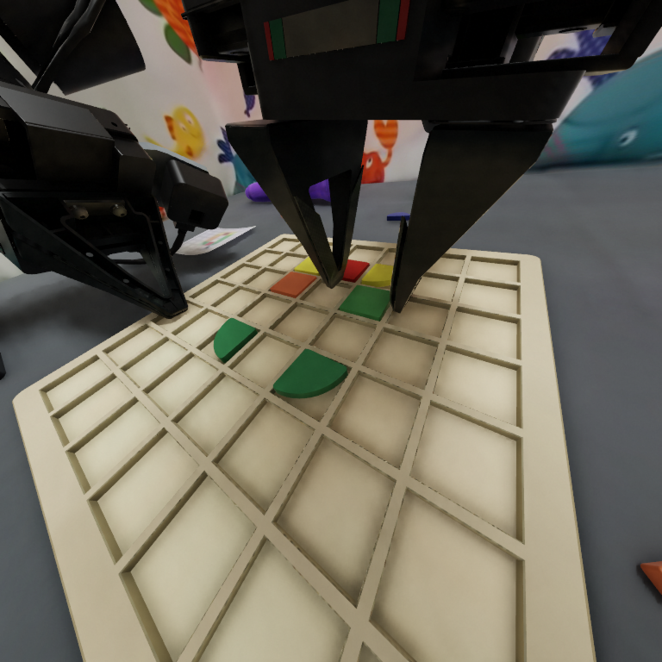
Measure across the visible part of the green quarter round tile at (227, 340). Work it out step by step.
Actual size ≈ 2.3 cm
Opposite edges: (215, 353), (245, 323)
Size in the image = √((245 − 215)² + (353 − 323)²) = 42 px
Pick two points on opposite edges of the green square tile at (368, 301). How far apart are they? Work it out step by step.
Actual size ≈ 2.5 cm
Opposite edges: (348, 296), (388, 307)
Size in the image = √((388 − 348)² + (307 − 296)²) = 41 px
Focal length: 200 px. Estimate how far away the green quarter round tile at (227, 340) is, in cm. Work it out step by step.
Distance from the camera = focal length × actual size / size in the image = 200 × 2.3 / 42 = 11.0 cm
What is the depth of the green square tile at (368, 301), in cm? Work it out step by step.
Distance from the camera = focal length × actual size / size in the image = 200 × 2.5 / 41 = 12.2 cm
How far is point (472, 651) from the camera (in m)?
0.041
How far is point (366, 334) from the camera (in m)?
0.106
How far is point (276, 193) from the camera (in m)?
0.079
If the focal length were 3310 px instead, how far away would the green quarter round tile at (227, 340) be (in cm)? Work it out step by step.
Distance from the camera = focal length × actual size / size in the image = 3310 × 2.3 / 42 = 181.3 cm
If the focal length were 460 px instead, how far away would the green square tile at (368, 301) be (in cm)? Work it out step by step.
Distance from the camera = focal length × actual size / size in the image = 460 × 2.5 / 41 = 28.0 cm
